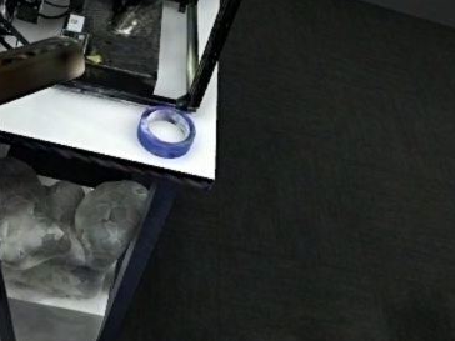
The span of the blue tape roll at (185, 121) from edge to edge is 9.9 cm.
From the viewpoint of this photo, the blue tape roll at (185, 121) is 95.4 cm away.
